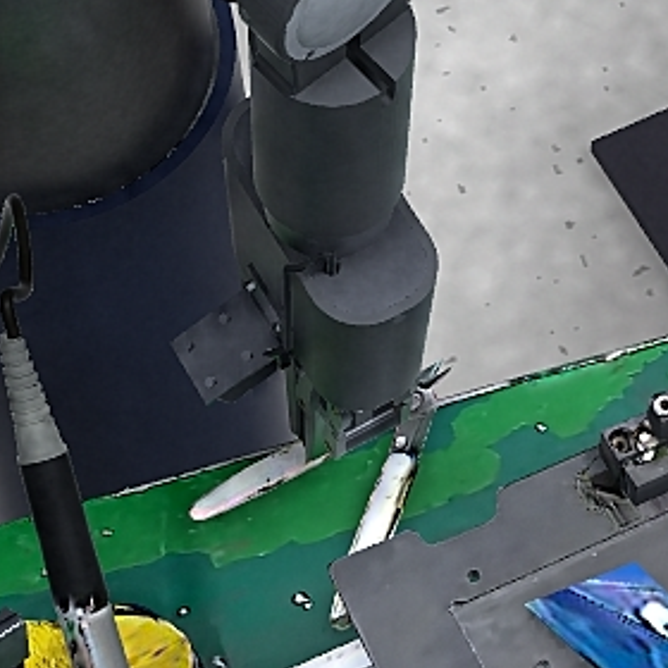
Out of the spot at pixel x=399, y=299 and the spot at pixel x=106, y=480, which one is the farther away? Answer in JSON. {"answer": "spot at pixel x=106, y=480"}
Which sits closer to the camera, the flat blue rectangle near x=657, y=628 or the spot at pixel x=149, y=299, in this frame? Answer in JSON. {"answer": "flat blue rectangle near x=657, y=628"}
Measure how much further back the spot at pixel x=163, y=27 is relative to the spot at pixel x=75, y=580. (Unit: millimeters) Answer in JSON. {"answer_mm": 169}
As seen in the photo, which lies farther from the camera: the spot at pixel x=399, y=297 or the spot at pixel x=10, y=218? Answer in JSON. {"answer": "spot at pixel x=10, y=218"}
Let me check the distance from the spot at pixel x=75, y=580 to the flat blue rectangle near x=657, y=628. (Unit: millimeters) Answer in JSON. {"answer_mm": 197}
